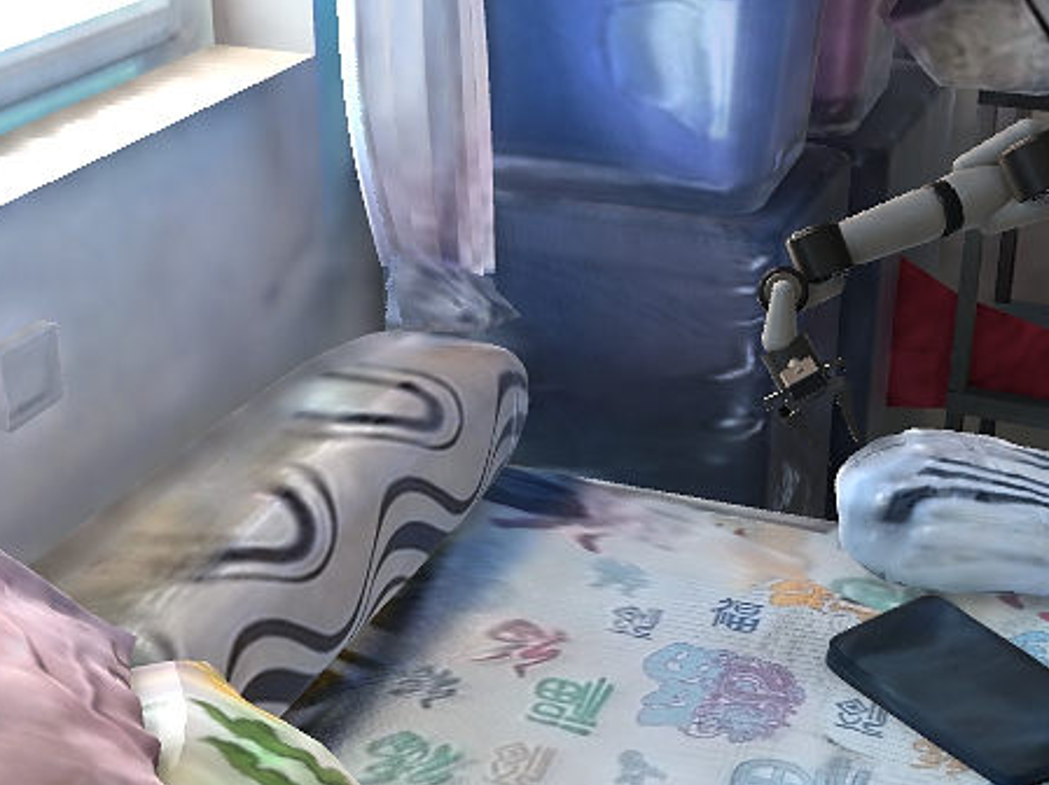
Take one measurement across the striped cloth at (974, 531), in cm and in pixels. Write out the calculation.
Actual span ≈ 18.0 cm
Endpoints: (969, 592), (984, 434)
Span in pixels = √((984 − 969)² + (592 − 434)²) = 159 px
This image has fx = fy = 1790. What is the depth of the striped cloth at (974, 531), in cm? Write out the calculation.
Depth = focal length × actual span ÷ span in pixels = 1790 × 18.0 ÷ 159 = 202.6 cm
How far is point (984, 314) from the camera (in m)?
2.678
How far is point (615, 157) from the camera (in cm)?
226.8
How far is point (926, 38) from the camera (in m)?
2.441
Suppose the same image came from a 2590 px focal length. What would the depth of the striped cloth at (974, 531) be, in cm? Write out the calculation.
Depth = focal length × actual span ÷ span in pixels = 2590 × 18.0 ÷ 159 = 293.2 cm
